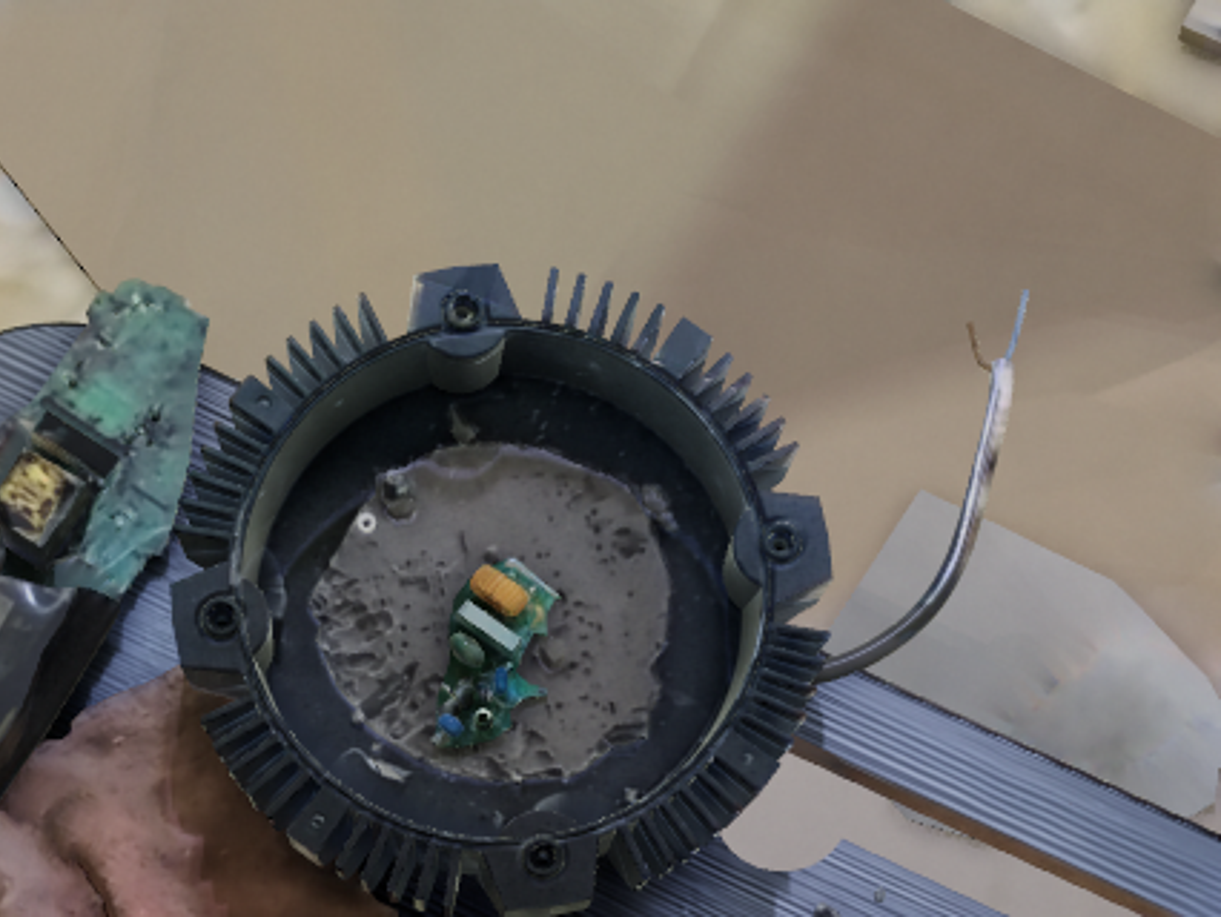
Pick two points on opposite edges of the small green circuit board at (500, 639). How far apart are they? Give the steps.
Real size ≈ 5.3 cm
Edges: (485, 742), (512, 559)
Apparent size = sqrt((512 - 485)^2 + (742 - 559)^2) = 185 px
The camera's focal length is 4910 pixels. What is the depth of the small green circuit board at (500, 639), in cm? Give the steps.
Distance from the camera = focal length * real size / apparent size = 4910 * 5.3 / 185 = 140.7 cm
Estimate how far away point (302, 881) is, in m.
1.383
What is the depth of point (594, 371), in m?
1.388
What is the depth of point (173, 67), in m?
1.817
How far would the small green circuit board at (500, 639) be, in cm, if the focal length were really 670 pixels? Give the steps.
Distance from the camera = focal length * real size / apparent size = 670 * 5.3 / 185 = 19.2 cm
